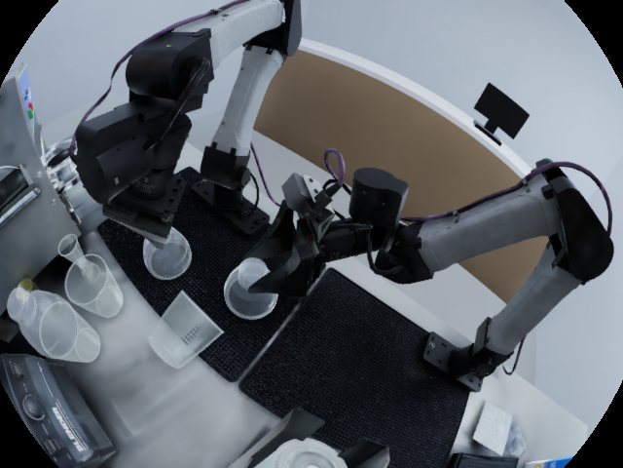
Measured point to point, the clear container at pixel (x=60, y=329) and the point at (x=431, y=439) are 25.0 inches apart.
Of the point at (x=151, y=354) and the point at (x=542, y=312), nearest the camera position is the point at (x=542, y=312).
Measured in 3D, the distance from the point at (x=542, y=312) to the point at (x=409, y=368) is 10.7 inches.
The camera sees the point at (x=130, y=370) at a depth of 10.3 inches.
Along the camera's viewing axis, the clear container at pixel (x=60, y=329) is 6.3 inches out.
